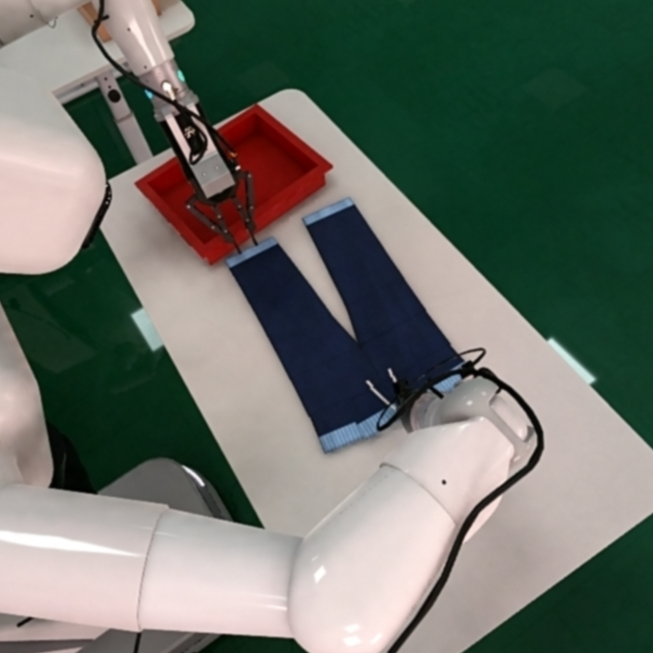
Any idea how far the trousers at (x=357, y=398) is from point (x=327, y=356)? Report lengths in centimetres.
A string stretched from the trousers at (x=357, y=398) to point (x=327, y=356) would measure 10.1 centimetres.
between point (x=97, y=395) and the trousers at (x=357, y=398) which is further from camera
Ranking point (x=97, y=395) and the trousers at (x=357, y=398) by depth, the farther comes out as point (x=97, y=395).
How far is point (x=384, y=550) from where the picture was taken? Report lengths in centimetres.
Measured from the camera, point (x=384, y=550) is 42.5 centimetres away.
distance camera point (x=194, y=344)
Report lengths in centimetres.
Point (x=194, y=344) lies at roughly 109.1 centimetres from the camera.
